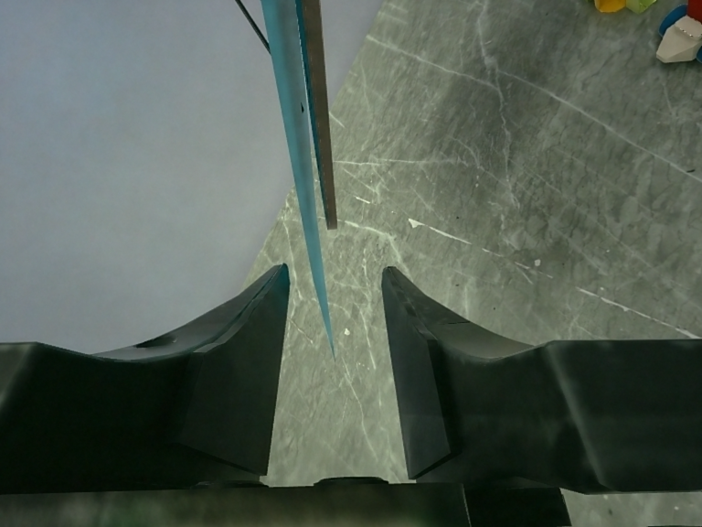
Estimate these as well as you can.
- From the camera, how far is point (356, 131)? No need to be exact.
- 60cm
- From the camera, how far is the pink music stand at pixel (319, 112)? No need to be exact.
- 12cm
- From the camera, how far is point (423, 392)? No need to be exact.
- 8cm
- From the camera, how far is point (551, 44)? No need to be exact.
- 43cm
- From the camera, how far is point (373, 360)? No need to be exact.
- 47cm
